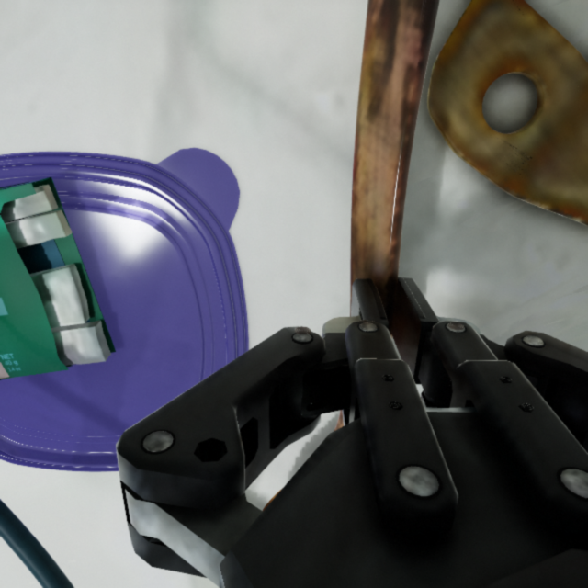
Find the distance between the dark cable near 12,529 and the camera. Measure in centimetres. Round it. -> 19 centimetres
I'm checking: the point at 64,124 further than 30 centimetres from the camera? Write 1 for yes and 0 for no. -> 0
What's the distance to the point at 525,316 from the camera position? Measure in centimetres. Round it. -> 23 centimetres
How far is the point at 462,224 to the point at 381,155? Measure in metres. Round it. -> 0.08 metres
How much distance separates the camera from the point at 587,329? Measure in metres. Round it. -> 0.23 metres
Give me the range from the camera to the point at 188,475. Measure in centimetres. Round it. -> 8 centimetres
